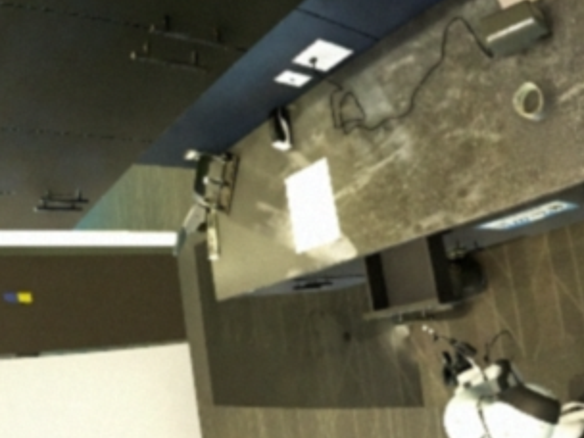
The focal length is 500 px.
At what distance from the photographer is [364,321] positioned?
268.2 centimetres

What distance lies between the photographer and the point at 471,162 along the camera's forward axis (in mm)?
1268

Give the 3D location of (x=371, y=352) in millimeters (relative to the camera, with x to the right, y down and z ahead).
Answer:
(436, 716, 2623)

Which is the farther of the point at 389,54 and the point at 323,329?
the point at 323,329

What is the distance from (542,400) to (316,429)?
8.089ft

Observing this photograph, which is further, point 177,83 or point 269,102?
point 269,102

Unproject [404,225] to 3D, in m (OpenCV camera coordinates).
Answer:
(0.327, 0.018, 1.438)

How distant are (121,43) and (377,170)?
3.018 ft

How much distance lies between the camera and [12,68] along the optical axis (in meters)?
0.79

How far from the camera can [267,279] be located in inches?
76.15

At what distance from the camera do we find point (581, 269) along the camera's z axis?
69.93 inches

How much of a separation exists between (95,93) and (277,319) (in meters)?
2.52

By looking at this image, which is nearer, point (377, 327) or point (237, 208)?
point (237, 208)

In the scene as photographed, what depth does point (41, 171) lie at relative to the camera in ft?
4.12

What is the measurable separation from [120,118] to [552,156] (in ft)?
3.32

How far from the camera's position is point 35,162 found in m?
1.19

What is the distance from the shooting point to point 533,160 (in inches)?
44.46
